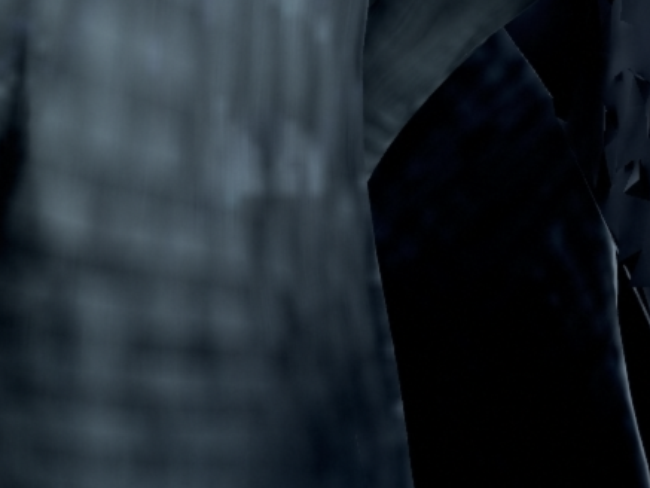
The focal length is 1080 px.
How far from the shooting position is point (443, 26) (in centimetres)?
8.6

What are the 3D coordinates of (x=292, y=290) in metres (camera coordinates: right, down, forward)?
(-0.001, 0.002, 0.046)

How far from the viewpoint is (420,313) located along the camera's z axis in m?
0.108

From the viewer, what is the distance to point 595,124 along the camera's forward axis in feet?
0.268

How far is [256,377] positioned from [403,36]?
0.047 metres

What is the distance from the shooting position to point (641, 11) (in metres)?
0.071

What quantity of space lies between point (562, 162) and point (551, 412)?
0.086ft

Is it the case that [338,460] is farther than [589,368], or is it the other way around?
[589,368]

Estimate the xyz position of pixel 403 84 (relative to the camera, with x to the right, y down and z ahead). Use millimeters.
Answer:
(7, -13, 89)

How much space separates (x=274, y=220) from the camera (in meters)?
0.044

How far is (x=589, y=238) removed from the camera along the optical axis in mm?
113

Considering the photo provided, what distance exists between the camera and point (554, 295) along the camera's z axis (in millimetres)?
109

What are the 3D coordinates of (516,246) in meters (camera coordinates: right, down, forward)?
(0.019, 0.000, 0.110)

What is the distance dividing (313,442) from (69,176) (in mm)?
18

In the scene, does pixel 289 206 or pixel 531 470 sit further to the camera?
pixel 531 470

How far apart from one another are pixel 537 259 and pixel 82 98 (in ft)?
0.253

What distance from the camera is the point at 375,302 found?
0.050 metres

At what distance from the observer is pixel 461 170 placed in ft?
0.367

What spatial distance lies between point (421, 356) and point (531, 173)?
2.3cm
